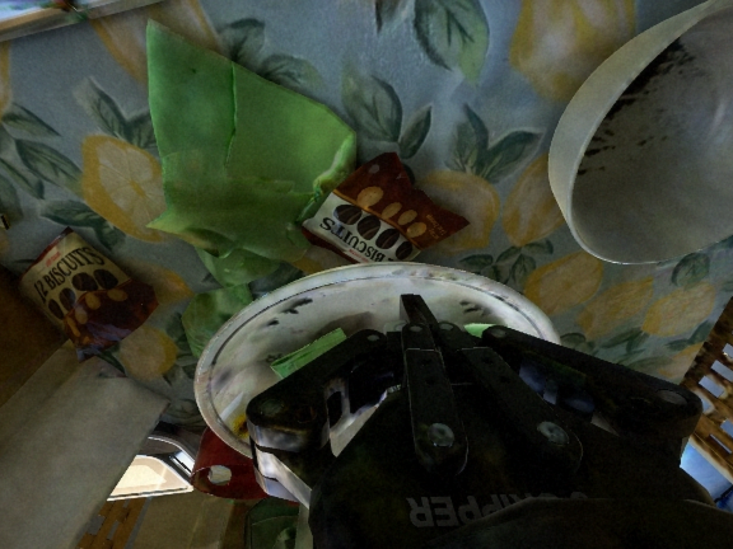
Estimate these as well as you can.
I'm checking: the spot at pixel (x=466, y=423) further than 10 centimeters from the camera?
Nope

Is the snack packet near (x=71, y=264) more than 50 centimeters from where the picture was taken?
Nope

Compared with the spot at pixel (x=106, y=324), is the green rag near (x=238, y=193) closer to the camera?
Yep

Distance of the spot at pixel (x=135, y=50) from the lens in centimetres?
17.1

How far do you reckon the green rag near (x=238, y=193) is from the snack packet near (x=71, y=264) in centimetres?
15.9

